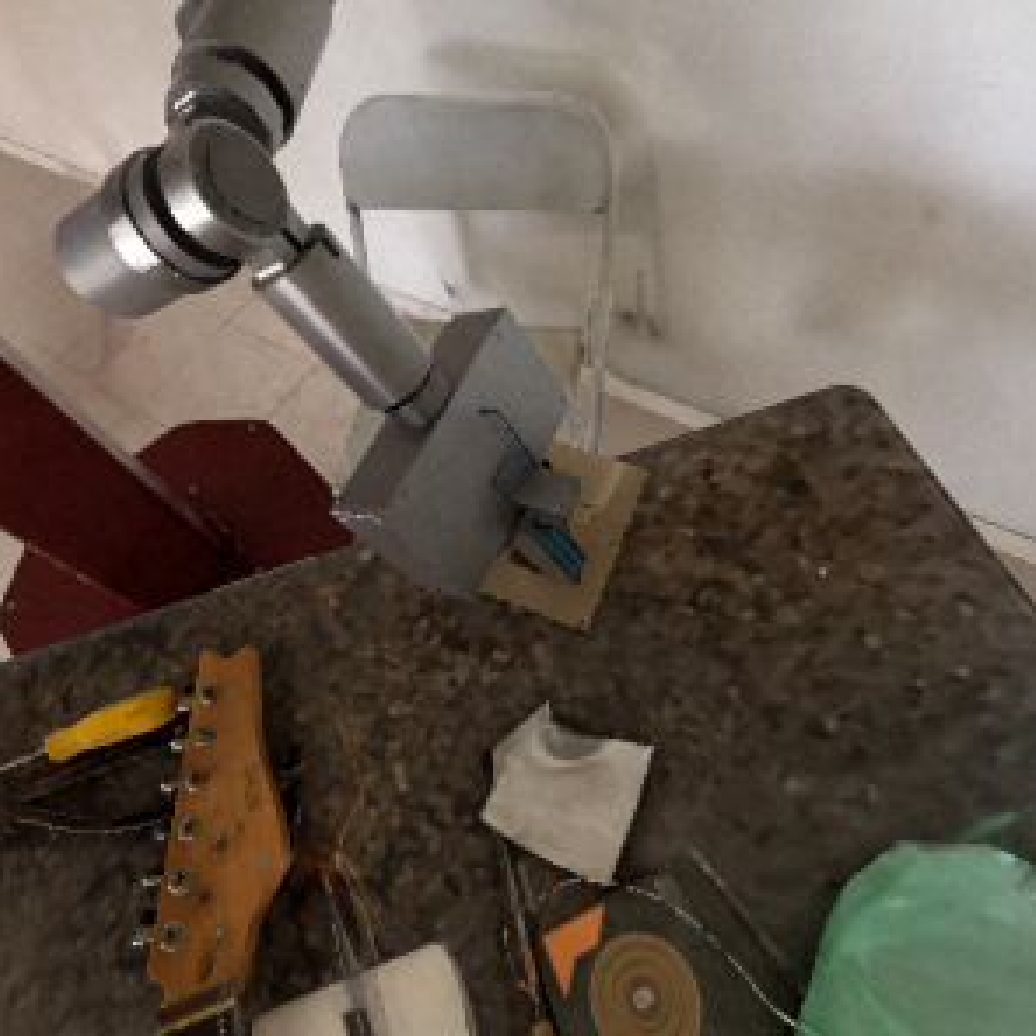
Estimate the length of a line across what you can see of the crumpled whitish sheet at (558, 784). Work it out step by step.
True size ≈ 8.8 cm
Endpoints: (494, 757), (633, 817)
Size in pixels = √((633 − 494)² + (817 − 757)²) = 151 px
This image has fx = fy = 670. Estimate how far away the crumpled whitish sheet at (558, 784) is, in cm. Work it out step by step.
Distance = focal length × true size / size in pixels = 670 × 8.8 / 151 = 39.0 cm
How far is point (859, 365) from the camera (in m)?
1.08
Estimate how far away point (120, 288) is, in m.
0.29
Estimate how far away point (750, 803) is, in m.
0.40
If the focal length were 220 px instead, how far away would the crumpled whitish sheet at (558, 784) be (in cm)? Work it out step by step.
Distance = focal length × true size / size in pixels = 220 × 8.8 / 151 = 12.8 cm
